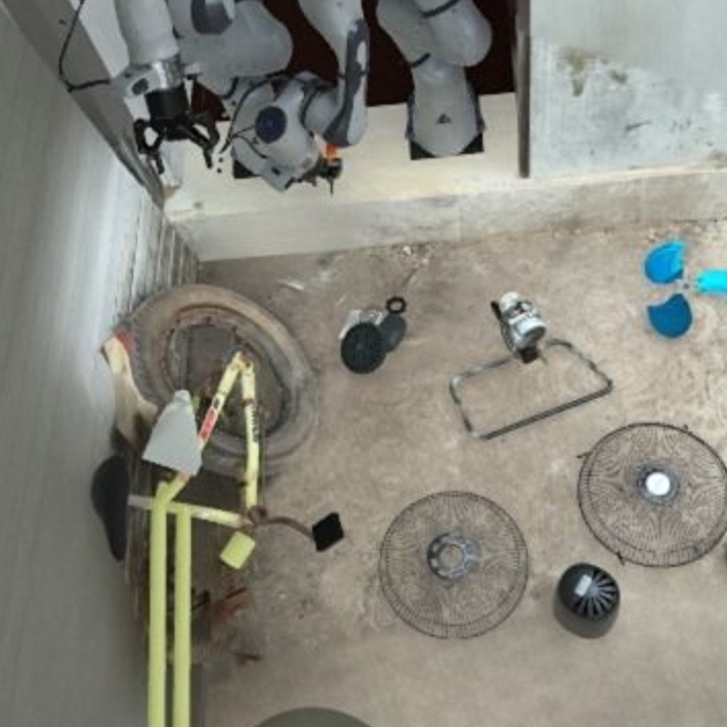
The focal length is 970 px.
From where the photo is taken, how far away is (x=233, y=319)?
2.153 metres

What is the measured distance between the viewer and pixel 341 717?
174.6 cm

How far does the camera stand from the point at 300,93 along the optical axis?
1.864 meters

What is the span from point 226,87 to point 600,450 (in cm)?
109.5

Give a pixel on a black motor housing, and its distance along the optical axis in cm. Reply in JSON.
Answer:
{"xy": [586, 586], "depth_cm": 178.1}

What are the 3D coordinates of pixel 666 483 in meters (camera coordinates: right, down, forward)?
(0.613, 0.243, 1.942)

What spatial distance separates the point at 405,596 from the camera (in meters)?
1.934

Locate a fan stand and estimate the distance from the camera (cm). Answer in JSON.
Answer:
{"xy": [532, 329], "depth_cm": 190.9}

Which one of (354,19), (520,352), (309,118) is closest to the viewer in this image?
(354,19)

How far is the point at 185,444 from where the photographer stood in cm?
175.1

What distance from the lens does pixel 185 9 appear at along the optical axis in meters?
1.678

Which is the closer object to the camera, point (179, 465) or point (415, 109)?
point (179, 465)

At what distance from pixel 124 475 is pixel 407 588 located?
612 mm

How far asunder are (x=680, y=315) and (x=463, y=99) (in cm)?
68.0

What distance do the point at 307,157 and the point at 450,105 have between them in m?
0.368

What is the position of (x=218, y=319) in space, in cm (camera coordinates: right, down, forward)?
(-31.8, -9.7, 213.2)

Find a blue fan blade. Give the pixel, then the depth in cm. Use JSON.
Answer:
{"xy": [664, 315], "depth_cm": 214.5}

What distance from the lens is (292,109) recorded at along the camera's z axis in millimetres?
1853

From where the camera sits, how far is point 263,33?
6.405ft

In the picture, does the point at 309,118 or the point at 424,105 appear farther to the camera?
the point at 424,105
